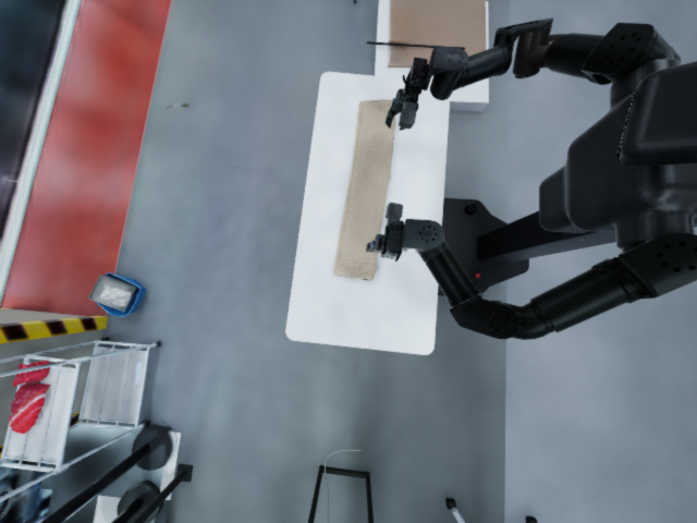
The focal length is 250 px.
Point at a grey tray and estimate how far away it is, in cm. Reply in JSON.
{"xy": [108, 280], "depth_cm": 172.6}
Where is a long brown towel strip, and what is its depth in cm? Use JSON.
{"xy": [358, 260], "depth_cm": 100.6}
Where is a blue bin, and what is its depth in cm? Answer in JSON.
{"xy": [141, 298], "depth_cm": 178.5}
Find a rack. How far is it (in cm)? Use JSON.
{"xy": [120, 387], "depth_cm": 166.2}
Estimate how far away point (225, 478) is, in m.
1.649
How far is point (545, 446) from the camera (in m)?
1.622
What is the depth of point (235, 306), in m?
1.793
